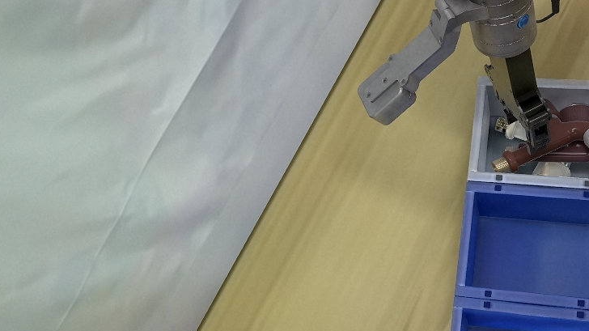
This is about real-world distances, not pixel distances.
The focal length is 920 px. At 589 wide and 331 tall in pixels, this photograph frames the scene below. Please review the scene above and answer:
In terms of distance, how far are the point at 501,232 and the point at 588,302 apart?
0.484 ft

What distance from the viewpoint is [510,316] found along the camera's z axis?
2.997 ft

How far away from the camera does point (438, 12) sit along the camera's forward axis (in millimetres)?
798

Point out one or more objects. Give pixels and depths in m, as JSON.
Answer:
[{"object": "blue bin", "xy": [544, 229], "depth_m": 1.003}]

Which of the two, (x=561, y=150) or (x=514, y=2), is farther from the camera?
(x=561, y=150)

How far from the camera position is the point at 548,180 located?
3.101ft

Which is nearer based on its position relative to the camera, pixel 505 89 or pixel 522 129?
pixel 505 89

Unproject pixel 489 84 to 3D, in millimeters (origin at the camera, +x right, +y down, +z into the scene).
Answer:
(212, -88, 1002)

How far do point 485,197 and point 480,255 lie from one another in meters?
0.08

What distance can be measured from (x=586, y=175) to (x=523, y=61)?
242 mm

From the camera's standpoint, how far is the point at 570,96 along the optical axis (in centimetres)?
99.5

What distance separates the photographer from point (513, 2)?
76.2 cm

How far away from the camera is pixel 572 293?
97.0cm

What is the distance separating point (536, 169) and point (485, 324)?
0.18 m

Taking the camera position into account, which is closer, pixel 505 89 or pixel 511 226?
pixel 505 89

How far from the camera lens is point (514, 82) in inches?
33.35

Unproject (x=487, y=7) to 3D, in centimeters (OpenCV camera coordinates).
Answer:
(16.0, -13.1, 76.7)

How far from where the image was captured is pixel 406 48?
0.82 meters
